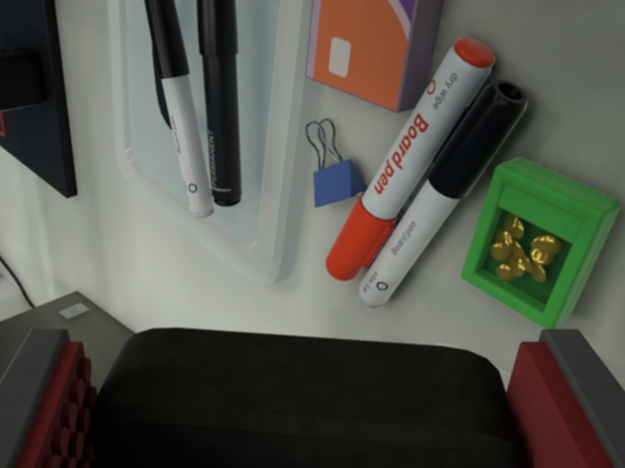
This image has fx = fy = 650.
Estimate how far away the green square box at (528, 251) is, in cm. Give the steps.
True span ≈ 5.5 cm
Edges: (504, 304), (563, 176)
Span in the image = √((563 - 504)² + (304 - 176)²) = 141 px
Depth = focal length · true span / span in the image = 650 · 5.5 / 141 = 25.4 cm
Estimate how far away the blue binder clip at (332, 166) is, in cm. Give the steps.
True span ≈ 4.0 cm
Edges: (319, 122), (342, 200)
Span in the image = √((342 - 319)² + (200 - 122)²) = 81 px
Depth = focal length · true span / span in the image = 650 · 4.0 / 81 = 32.1 cm
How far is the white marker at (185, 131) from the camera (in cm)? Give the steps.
True span ≈ 8.5 cm
Edges: (175, 77), (203, 217)
Span in the image = √((203 - 175)² + (217 - 77)²) = 143 px
Depth = focal length · true span / span in the image = 650 · 8.5 / 143 = 38.6 cm
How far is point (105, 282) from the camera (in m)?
0.626
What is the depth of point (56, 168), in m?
0.601
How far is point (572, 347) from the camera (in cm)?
8.1
